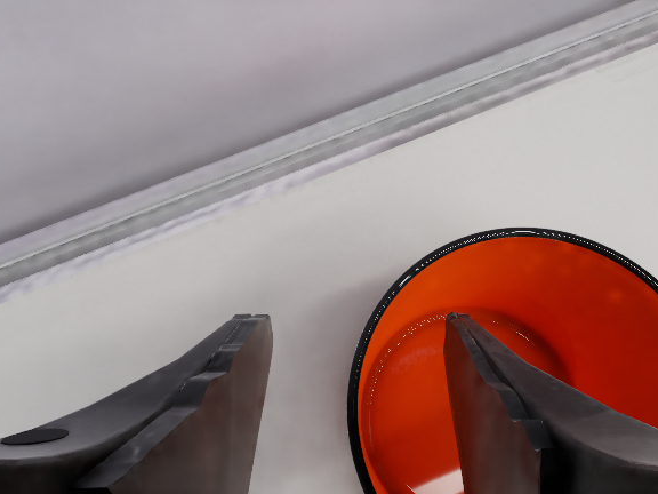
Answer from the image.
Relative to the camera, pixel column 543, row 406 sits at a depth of 8.7 centimetres.
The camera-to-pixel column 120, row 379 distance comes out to 22.6 centimetres.
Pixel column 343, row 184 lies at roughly 24.6 centimetres from the camera.
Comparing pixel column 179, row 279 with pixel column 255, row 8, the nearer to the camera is pixel column 255, row 8.
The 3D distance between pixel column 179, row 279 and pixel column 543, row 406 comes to 17.6 centimetres.
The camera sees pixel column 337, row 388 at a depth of 22.1 centimetres.
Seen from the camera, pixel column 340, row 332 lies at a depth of 22.8 centimetres.
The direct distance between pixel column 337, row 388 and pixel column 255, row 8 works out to 14.0 centimetres.
